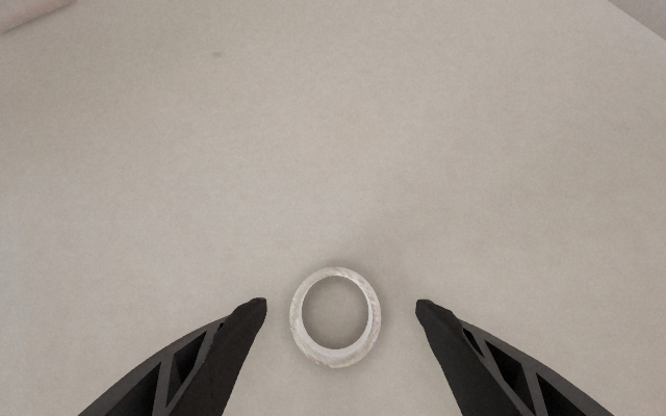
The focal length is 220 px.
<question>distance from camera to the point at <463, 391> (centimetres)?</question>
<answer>6.7</answer>
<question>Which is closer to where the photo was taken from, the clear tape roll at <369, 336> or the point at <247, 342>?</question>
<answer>point at <247, 342></answer>
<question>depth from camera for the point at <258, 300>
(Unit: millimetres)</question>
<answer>94</answer>
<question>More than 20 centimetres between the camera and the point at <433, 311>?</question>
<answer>No</answer>
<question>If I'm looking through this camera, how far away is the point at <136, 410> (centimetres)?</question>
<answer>5.4</answer>
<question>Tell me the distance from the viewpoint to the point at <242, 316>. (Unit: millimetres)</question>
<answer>81</answer>
